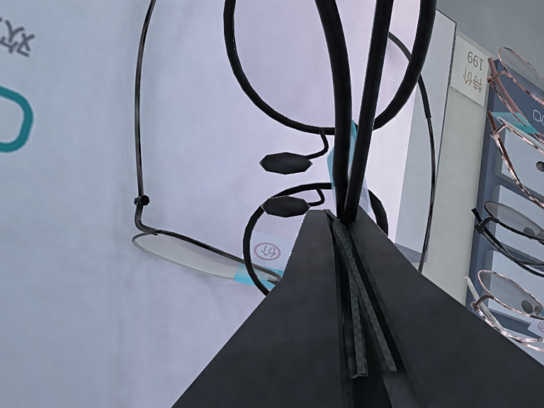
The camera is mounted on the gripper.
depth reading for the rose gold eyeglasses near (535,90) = 41 centimetres
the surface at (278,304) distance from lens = 9 centimetres
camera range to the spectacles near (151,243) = 23 centimetres
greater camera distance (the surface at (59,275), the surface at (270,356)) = the surface at (59,275)
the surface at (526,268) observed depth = 42 centimetres
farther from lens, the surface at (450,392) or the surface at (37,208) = the surface at (37,208)
